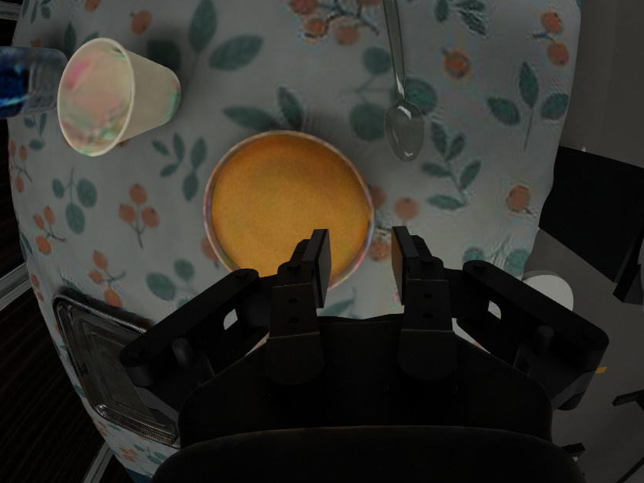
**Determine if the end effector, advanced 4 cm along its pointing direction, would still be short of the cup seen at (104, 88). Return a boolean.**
True

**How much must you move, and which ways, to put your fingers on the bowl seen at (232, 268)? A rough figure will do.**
Left 9 cm, down 4 cm, forward 6 cm.

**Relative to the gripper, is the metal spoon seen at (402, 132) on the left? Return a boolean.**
False

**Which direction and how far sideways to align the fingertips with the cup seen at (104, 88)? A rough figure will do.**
Left 20 cm.

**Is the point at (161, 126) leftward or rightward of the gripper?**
Left.

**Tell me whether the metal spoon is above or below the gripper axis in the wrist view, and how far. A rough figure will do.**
Up 5 cm.

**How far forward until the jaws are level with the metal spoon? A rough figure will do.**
11 cm.

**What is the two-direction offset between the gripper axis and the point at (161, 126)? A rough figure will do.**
Left 17 cm, up 6 cm.

